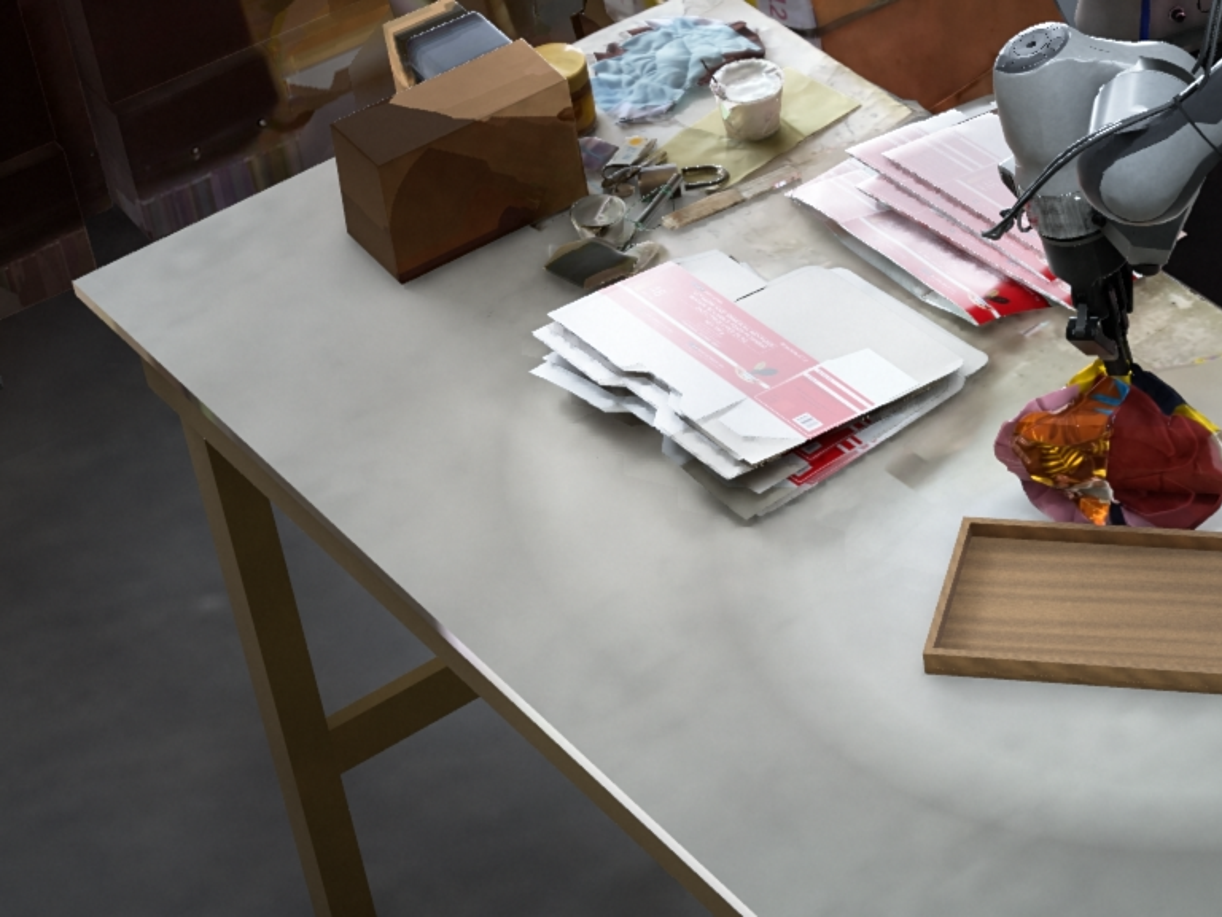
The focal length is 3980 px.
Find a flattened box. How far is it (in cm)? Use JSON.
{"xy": [780, 382], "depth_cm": 383.8}
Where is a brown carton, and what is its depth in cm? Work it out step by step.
Pixel: (411, 179)
Opposite edges: (343, 213), (572, 112)
Span in pixels = √((572 − 343)² + (213 − 112)²) = 250 px
Physical span ≈ 26.3 cm
Distance = focal length × physical span / span in pixels = 3980 × 26.3 / 250 = 418.7 cm
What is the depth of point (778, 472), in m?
3.778
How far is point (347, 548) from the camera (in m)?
3.907
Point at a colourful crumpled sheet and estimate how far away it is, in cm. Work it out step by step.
Pixel: (1155, 460)
Opposite edges: (1039, 398), (1202, 523)
Span in pixels = √((1202 − 1039)² + (523 − 398)²) = 205 px
Physical span ≈ 19.2 cm
Distance = focal length × physical span / span in pixels = 3980 × 19.2 / 205 = 372.8 cm
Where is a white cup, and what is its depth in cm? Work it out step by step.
Pixel: (758, 120)
Opposite edges: (747, 59), (747, 139)
Span in pixels = 139 − 59 = 80 px
Physical span ≈ 9.0 cm
Distance = focal length × physical span / span in pixels = 3980 × 9.0 / 80 = 447.8 cm
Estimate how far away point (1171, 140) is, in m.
3.290
